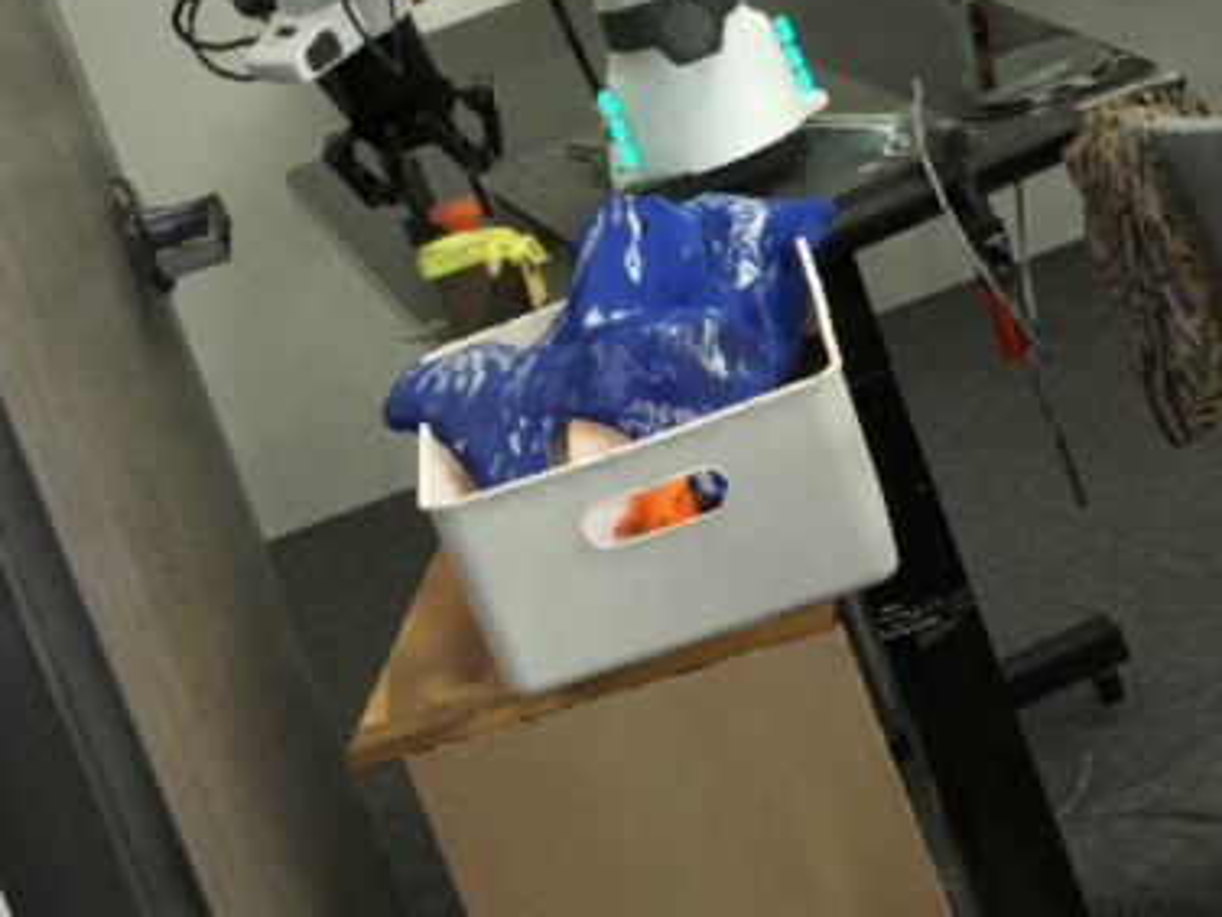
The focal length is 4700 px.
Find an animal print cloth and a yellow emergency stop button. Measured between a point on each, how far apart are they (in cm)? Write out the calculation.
Animal print cloth: at (1184, 349), depth ≈ 338.0 cm
Yellow emergency stop button: at (479, 297), depth ≈ 349.7 cm
Offset across the image ≈ 51.4 cm
Depth offset = 349.7 - 338.0 = 11.7 cm
Total distance = √(offset across the image² + depth offset²) = √(51.4² + 11.7²) = 52.7 cm
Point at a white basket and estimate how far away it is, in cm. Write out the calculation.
Position in the image: (814, 463)
Edge pixels: (442, 543), (852, 406)
Apparent size = √((852 - 442)² + (543 - 406)²) = 432 px
True size ≈ 28.2 cm
Distance = focal length · true size / apparent size = 4700 · 28.2 / 432 = 306.8 cm
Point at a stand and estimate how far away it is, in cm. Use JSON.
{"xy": [1002, 89], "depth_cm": 379.1}
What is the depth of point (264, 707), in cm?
337.3
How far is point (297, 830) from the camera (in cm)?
330.4
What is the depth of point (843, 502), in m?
3.075
